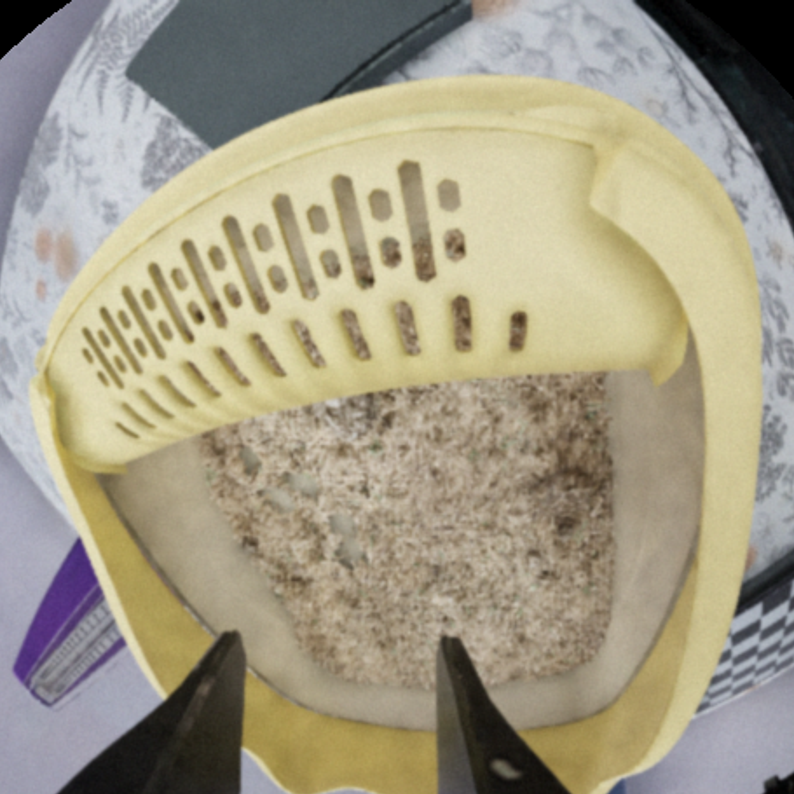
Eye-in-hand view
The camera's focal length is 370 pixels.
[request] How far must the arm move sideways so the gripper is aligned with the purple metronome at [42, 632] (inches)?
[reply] 10.0 inches left
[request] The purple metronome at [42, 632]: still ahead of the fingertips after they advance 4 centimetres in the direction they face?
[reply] Yes
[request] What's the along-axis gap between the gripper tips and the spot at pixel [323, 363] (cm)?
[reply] 10.0 centimetres
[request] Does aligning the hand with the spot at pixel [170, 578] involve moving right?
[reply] No
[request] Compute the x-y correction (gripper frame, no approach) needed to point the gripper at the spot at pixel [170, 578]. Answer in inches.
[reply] 4.5 inches left, 1.2 inches down
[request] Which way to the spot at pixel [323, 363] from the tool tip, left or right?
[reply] Left
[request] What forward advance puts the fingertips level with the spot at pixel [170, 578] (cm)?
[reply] 9.2 centimetres
